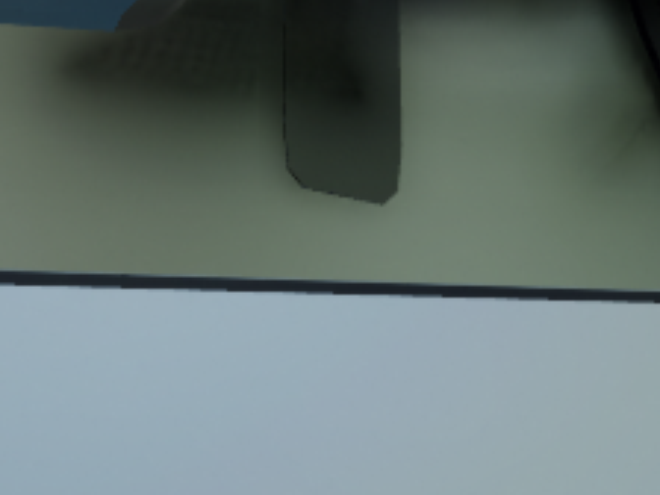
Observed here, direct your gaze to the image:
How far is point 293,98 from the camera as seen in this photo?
26.1 cm

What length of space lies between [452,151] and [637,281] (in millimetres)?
57

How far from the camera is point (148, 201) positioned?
0.822 feet

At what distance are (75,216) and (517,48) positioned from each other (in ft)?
0.38

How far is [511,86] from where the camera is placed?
28.1 centimetres

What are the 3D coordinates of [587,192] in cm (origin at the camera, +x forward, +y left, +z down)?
(28.2, -6.4, -1.4)

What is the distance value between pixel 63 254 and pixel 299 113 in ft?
0.20

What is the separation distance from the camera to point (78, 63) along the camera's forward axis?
0.822ft

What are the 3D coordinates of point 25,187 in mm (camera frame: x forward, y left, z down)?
(243, 64, -13)

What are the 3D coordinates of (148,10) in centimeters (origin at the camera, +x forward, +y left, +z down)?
(24.4, 3.9, -5.1)

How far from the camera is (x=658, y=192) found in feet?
0.94

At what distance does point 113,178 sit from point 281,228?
3.8 cm

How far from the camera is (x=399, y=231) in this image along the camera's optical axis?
266mm

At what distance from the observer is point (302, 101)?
10.28 inches

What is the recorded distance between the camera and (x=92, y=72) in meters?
0.25

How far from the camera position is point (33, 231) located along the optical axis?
24.3cm
